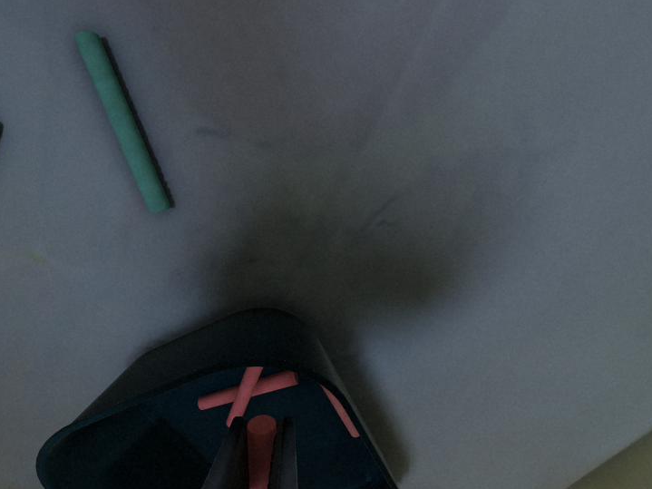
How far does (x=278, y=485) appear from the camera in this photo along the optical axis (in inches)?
2.66

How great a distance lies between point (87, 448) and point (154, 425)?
1.93 inches

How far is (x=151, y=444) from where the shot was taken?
165 mm

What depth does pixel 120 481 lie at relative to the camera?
13.8cm

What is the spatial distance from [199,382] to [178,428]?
0.174 feet

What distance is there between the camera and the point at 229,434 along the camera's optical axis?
85mm

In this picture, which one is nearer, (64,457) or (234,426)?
(234,426)

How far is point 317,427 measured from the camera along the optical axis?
0.670 feet

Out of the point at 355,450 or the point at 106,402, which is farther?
the point at 355,450

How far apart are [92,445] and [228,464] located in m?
0.13

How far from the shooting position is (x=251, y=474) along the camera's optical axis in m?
0.09

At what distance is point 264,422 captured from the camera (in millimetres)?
92

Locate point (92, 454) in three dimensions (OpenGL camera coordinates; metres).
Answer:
(-0.139, -0.125, -0.130)

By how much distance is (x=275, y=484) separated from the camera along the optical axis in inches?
2.68

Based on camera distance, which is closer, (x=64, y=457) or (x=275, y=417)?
(x=64, y=457)

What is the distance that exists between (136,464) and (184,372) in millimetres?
118

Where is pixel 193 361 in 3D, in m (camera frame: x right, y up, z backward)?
(-0.064, -0.057, -0.115)
